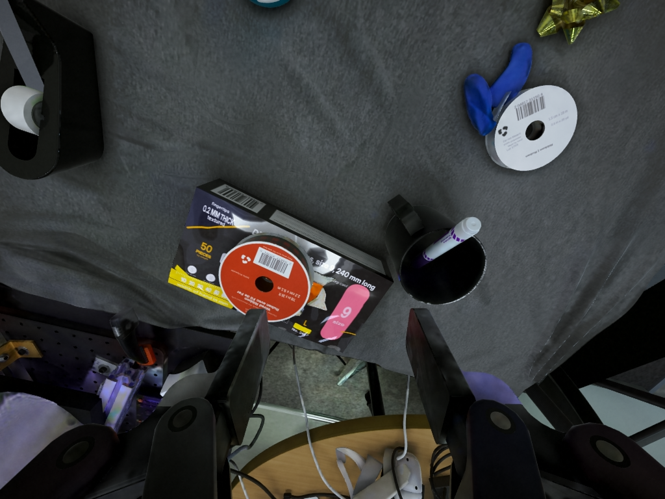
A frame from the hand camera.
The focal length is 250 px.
The spot at (55, 294) is at a depth of 38.0 cm.
Weighing the white marker at (471, 225) against the white ribbon spool at (543, 109) for camera distance, the nearer is the white marker.
For the spot at (121, 322) versus the orange-red ribbon spool at (289, 273), the deeper object is the spot at (121, 322).
The estimated distance from the white ribbon spool at (543, 109) to the orange-red ribbon spool at (289, 273) is 31.3 cm.
The camera sees the spot at (120, 329) at a depth of 36.2 cm.
The spot at (92, 479) lies at roughly 4.9 cm from the camera.
Of the spot at (532, 286) and the spot at (577, 366), the camera is farther from the spot at (577, 366).
